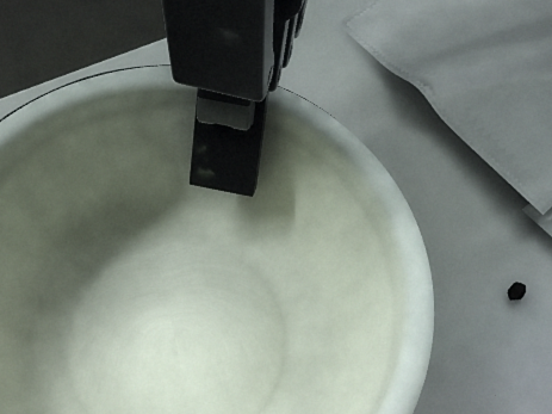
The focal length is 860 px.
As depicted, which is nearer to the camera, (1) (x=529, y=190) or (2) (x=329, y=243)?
(2) (x=329, y=243)

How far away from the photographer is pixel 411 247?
25.6 cm

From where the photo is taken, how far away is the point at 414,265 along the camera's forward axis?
254 mm

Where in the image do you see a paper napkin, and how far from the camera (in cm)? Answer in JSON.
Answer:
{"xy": [534, 92], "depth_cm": 35.1}

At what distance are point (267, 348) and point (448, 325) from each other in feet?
0.232

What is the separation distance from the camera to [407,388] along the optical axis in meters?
0.238

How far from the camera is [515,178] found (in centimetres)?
33.4

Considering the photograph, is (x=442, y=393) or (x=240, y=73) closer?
(x=240, y=73)

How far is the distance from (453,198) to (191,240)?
0.105 metres

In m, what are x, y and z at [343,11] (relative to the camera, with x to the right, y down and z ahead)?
(0.029, -0.084, 0.373)

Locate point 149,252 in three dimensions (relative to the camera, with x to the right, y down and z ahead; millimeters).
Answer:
(-45, 16, 306)

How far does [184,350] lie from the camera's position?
11.46 inches

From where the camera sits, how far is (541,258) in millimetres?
329

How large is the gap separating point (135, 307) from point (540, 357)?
0.481 feet

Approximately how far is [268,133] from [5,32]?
1194 millimetres

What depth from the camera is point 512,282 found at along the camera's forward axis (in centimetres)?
32.5

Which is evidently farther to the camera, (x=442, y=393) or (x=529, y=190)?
(x=529, y=190)

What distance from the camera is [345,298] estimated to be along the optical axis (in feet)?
0.941
